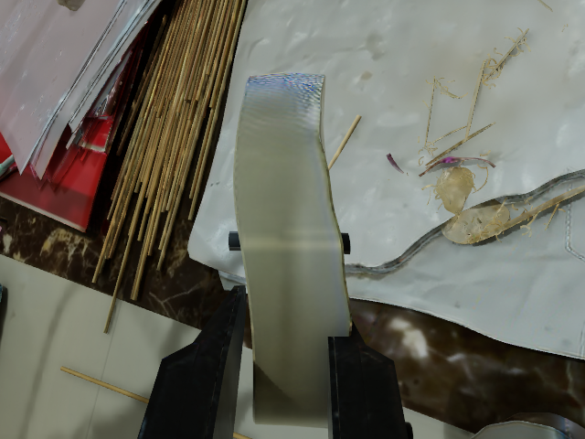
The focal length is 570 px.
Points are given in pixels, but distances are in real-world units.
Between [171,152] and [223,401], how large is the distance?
1.299 ft

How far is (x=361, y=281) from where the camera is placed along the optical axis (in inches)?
14.23

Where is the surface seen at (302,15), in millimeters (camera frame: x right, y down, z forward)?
(7, -153, 424)

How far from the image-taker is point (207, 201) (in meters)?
0.436

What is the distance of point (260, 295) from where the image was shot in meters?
0.115

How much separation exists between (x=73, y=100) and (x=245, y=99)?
44.3cm

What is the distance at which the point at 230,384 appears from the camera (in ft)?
0.378

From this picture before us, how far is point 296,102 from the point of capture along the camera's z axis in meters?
0.129

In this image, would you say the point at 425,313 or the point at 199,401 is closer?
the point at 199,401

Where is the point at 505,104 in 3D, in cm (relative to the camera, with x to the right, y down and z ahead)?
(12.5, -6.7, 32.8)

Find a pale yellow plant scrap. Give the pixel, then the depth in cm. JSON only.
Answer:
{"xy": [453, 180], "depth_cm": 33.2}

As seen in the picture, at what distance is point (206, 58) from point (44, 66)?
0.194 m

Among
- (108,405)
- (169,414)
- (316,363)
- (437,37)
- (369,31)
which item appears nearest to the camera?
(169,414)

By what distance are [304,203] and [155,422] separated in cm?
4.9

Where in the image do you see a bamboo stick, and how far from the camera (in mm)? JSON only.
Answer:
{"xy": [213, 20], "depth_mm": 472}

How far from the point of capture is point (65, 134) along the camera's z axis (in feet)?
1.817

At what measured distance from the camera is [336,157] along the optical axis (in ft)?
1.263

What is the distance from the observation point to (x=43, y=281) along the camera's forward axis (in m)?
0.553

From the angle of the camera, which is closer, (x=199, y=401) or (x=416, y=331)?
(x=199, y=401)
